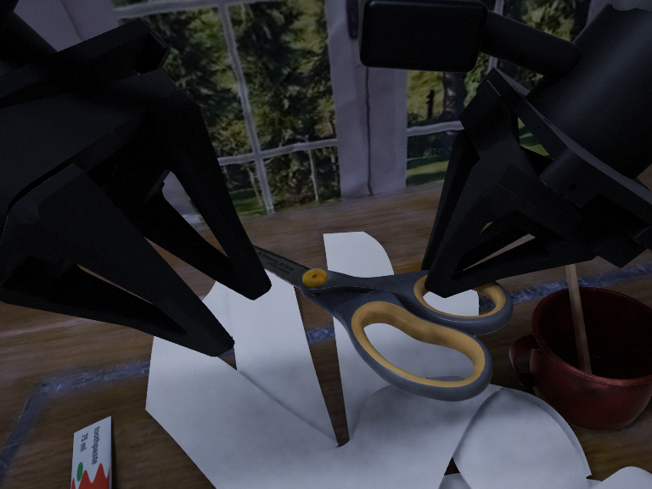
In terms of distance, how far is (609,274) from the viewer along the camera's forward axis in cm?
48.2

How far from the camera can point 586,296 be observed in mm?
376

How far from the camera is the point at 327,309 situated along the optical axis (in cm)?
24.3

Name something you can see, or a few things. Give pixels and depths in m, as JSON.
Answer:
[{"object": "grey scissors", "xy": [446, 329], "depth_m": 0.207}, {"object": "wooden toothbrush", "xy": [576, 319], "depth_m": 0.361}, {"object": "toothpaste tube", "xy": [88, 441], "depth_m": 0.420}]

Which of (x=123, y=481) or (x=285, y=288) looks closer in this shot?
(x=123, y=481)

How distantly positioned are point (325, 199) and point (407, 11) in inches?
21.95

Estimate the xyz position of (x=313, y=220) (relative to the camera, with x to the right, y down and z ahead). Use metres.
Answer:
(-0.019, -0.037, 0.667)

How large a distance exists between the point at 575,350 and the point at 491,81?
307 mm

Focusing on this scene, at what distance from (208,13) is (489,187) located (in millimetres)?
444

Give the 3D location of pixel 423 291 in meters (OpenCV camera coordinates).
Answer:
(0.053, 0.025, 0.238)

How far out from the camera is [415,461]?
1.084 feet

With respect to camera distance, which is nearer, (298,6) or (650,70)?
(650,70)

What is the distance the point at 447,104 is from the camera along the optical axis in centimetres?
61.7

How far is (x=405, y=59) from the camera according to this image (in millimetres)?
154

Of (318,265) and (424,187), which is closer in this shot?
(318,265)

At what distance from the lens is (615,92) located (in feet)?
0.516

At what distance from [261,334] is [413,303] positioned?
0.290 meters

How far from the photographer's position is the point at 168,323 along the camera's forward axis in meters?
0.156
